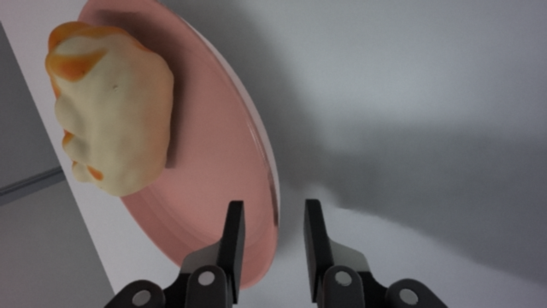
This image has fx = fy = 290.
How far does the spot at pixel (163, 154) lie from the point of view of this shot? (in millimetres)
207

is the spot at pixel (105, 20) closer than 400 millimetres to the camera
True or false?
true

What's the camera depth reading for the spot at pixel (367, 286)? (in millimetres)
96

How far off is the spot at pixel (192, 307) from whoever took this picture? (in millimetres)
83

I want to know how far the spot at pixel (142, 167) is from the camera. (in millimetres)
192

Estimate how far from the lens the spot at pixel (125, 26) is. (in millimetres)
180

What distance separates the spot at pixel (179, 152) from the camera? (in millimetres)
215

